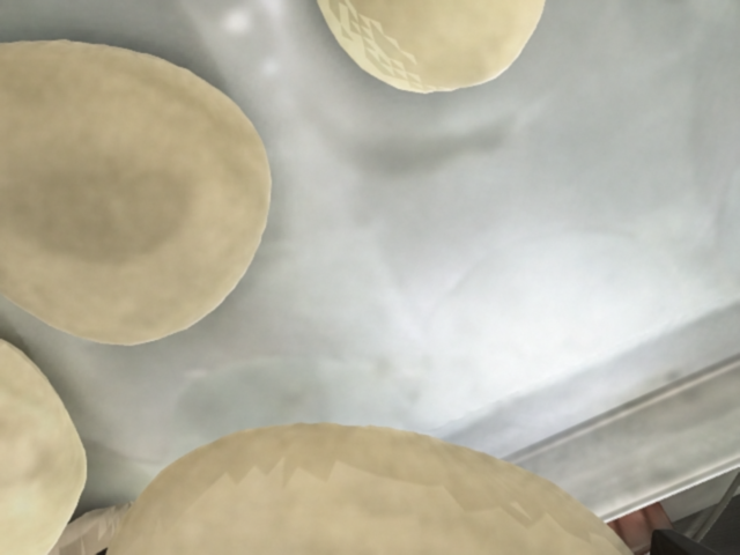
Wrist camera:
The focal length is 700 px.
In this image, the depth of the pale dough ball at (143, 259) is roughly thirteen centimetres.
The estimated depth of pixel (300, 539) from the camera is eight centimetres.
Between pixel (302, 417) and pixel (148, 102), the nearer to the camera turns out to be pixel (148, 102).
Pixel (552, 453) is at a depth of twenty-five centimetres.
